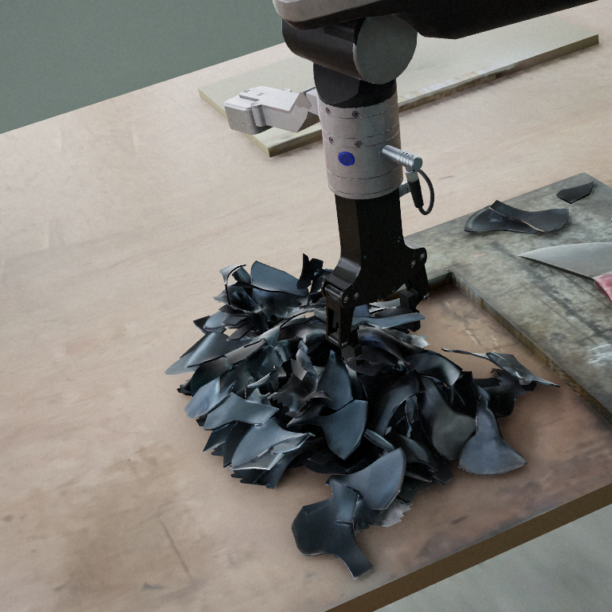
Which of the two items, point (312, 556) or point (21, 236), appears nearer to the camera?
point (312, 556)

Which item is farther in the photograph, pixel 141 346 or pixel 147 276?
pixel 147 276

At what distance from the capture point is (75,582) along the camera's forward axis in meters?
0.937

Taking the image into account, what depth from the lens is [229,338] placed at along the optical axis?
1.116m

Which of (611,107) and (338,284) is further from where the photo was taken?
(611,107)

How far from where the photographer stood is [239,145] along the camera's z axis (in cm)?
163.0

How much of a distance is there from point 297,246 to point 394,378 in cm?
37.9

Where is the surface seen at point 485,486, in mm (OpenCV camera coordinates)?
(141, 142, 941)

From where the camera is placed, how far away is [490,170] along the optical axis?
4.647 ft

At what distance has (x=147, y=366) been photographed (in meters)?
1.190

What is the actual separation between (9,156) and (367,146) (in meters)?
1.035

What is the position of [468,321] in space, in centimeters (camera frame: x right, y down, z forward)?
(15.5, 1.5, 114.8)

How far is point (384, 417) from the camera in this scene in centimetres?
97.1

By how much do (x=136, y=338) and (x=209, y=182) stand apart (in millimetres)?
364

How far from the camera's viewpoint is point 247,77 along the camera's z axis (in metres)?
1.813

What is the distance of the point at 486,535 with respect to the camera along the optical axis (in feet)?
2.933

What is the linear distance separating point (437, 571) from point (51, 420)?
1.419 feet
